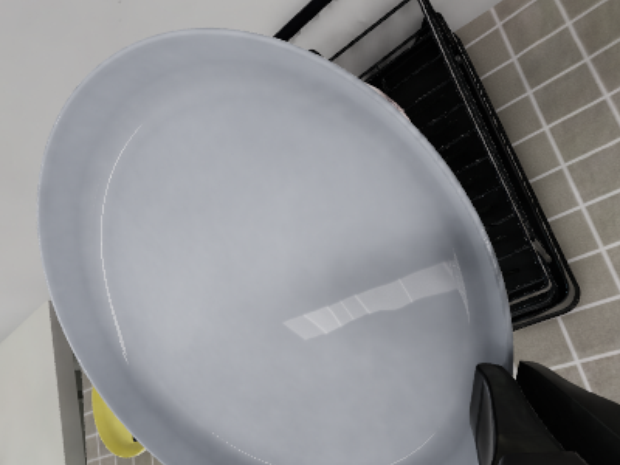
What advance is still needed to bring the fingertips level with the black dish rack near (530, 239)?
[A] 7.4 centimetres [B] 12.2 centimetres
[B]

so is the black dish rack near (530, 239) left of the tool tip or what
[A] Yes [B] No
[B]

